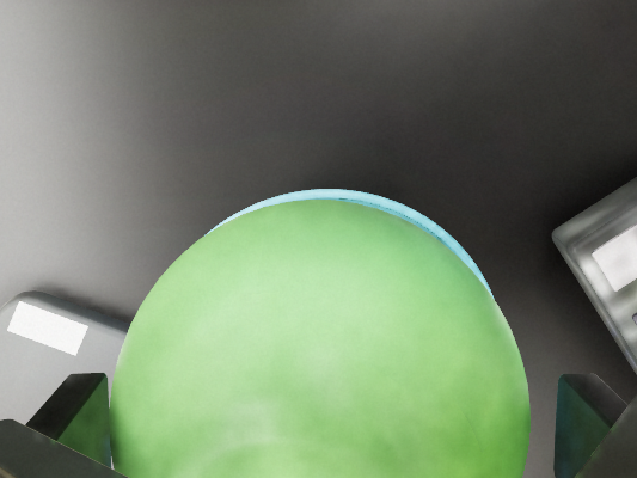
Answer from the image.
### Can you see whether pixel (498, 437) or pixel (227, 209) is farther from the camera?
pixel (227, 209)

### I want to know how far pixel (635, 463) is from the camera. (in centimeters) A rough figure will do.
9

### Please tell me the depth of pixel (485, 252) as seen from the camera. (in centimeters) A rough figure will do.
25

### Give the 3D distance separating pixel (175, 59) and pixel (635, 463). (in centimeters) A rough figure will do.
19

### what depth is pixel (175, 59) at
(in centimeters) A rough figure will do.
24

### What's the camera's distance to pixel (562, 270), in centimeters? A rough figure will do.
26

